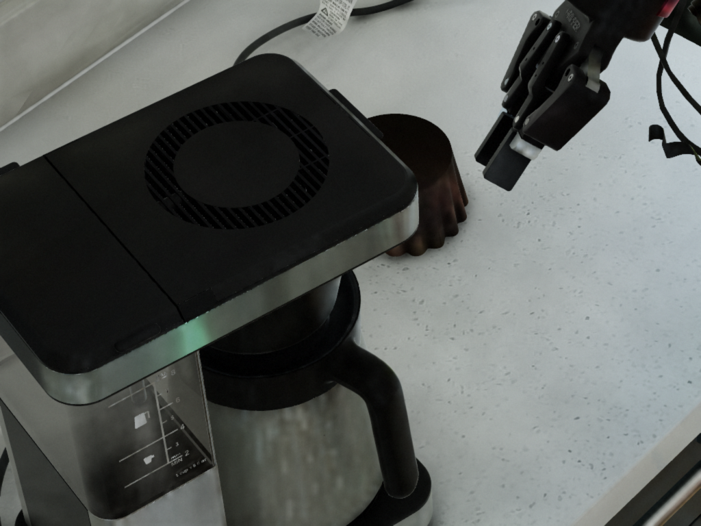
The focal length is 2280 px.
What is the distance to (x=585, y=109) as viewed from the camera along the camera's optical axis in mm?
1415

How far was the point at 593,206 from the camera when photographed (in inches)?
72.58

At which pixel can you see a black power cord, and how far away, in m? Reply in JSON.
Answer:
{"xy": [276, 30], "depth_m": 1.966}

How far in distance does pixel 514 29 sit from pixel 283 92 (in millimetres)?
588

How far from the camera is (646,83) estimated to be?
1941 mm

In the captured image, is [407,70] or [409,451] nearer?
[409,451]

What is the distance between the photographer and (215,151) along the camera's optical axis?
4.637ft

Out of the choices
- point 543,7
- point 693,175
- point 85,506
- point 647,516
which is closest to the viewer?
point 85,506

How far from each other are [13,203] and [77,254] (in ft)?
0.205

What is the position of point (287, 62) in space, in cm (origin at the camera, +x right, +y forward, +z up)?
(-4.0, 146.9, 12.9)

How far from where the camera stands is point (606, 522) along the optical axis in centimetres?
166.9

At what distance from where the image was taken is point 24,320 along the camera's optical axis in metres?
1.321

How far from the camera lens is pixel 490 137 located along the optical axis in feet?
4.910

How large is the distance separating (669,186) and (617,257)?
91mm

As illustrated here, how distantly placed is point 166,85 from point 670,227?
1.506 feet

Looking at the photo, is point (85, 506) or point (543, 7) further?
point (543, 7)

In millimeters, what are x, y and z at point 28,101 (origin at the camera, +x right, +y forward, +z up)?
(-276, 1956, 139)

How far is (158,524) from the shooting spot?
4.711 ft
